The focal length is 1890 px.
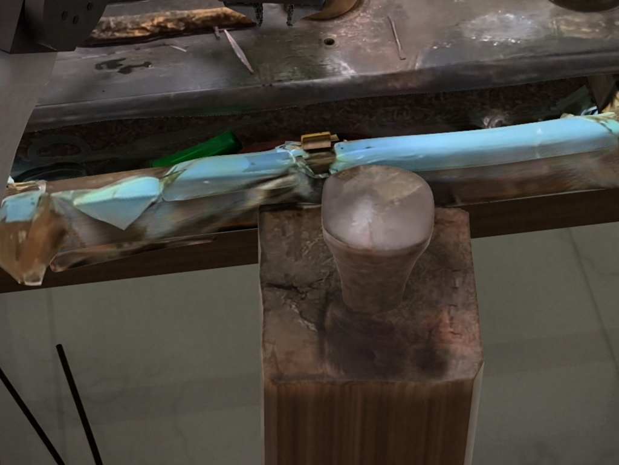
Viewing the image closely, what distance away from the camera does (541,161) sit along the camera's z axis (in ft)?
4.490

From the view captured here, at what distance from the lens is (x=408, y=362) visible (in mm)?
1251

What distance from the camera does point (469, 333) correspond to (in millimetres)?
1267

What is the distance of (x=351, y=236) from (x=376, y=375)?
9.8cm

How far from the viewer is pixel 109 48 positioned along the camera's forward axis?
1.371 m

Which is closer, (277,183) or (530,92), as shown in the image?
(277,183)

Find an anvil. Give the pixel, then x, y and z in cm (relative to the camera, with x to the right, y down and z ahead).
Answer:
(381, 230), at (4.6, -0.1, 121.6)

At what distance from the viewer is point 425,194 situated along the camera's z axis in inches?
48.85

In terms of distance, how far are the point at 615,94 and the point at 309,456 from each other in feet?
1.162

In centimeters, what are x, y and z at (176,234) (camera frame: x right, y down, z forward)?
(-9.6, 0.1, 136.0)

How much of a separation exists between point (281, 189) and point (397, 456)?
20.6 centimetres

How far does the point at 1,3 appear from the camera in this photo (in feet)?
2.851

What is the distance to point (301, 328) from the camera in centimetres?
127.1

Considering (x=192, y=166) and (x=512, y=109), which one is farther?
(x=512, y=109)

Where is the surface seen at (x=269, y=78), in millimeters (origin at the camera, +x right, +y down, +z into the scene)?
(-29, -110, 1351)

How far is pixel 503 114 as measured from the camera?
1.445 meters

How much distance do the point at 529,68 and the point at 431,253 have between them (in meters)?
0.166
